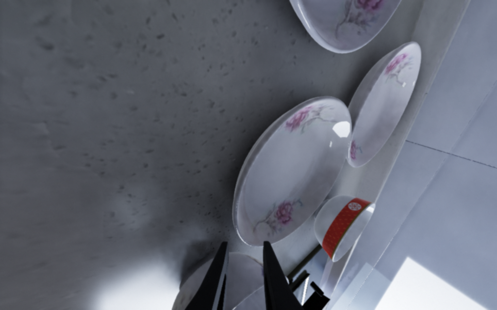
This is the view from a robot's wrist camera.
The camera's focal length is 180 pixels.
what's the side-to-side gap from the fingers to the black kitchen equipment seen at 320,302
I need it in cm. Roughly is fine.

The off-center distance of the black kitchen equipment seen at 320,302 from the gripper centerline is 15 cm to the right.

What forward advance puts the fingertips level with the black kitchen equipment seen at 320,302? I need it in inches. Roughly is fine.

Only counting the approach direction, the black kitchen equipment seen at 320,302 is forward of the fingertip plane by 4 in.

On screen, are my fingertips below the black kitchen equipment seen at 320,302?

No.

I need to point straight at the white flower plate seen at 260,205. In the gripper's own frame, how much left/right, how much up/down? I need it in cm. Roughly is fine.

In the gripper frame, pointing the fingers straight at the white flower plate seen at 260,205 calls for a shift of 1 cm to the right and 3 cm down.

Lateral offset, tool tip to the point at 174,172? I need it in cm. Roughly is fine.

With respect to the gripper tips, the lateral displacement of the point at 174,172 is 5 cm to the left.

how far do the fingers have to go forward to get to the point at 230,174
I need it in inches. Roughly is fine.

The forward distance from the fingertips along the approach axis to the point at 230,174 is 2 in.

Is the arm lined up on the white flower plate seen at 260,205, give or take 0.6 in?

No

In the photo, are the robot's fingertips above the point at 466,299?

Yes.

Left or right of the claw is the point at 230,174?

In the photo, the point at 230,174 is found to the left of the gripper.

